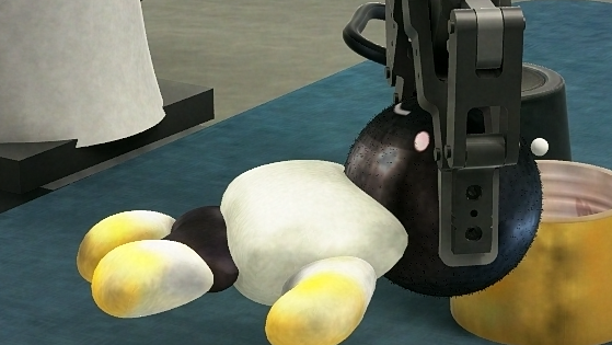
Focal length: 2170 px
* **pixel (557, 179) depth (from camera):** 1007 millimetres
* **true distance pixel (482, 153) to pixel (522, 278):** 170 millimetres
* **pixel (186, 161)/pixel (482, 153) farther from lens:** pixel (186, 161)
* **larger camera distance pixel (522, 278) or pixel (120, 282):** pixel (522, 278)
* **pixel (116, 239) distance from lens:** 838 millimetres
